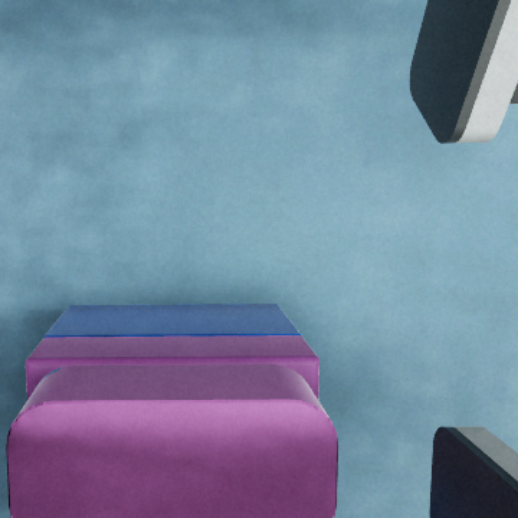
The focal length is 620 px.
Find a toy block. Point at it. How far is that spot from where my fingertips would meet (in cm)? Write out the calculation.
Where the fingertips would meet: at (189, 463), depth ≈ 11.6 cm
Toy block: at (223, 321), depth ≈ 16.4 cm
Forward = object depth − fingertip depth = 16.4 − 11.6 = 4.8 cm
Right of the fingertips ≈ 1.0 cm
Down from the fingertips ≈ -2.2 cm
Straight-line distance = √(forward² + right² + down²) = √(4.8² + 1.0² + (-2.2)²) = 5.4 cm
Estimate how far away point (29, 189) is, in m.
0.183
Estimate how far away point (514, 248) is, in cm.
18.4
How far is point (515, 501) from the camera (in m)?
0.083
